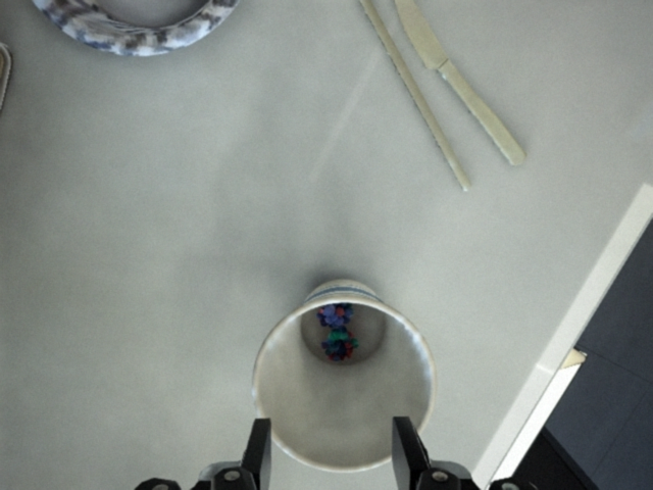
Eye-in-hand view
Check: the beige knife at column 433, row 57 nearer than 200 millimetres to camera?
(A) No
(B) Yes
A
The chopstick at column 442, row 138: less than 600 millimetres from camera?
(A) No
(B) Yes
B
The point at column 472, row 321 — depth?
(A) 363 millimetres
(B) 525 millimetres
A
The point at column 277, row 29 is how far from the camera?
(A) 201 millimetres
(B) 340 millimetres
B
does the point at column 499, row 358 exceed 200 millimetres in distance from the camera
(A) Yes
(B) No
A
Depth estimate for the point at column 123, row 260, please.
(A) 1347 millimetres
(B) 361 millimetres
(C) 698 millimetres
B
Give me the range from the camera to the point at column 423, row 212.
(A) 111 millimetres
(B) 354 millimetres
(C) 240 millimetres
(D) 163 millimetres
B
